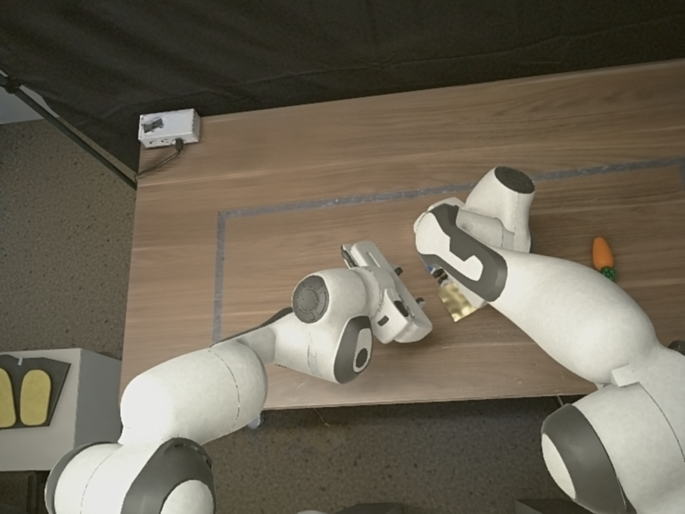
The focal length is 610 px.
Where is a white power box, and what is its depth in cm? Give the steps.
Position in the image: (185, 129)
Endpoints: (139, 129), (199, 129)
Size in the image = 199 − 139 = 60 px
Physical size ≈ 14.9 cm
Depth = focal length × physical size ÷ size in the image = 610 × 14.9 ÷ 60 = 151.5 cm
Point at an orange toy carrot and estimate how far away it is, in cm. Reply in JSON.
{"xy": [606, 261], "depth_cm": 123.9}
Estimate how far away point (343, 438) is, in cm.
209.4
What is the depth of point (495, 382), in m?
1.236
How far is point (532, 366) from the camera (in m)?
1.234
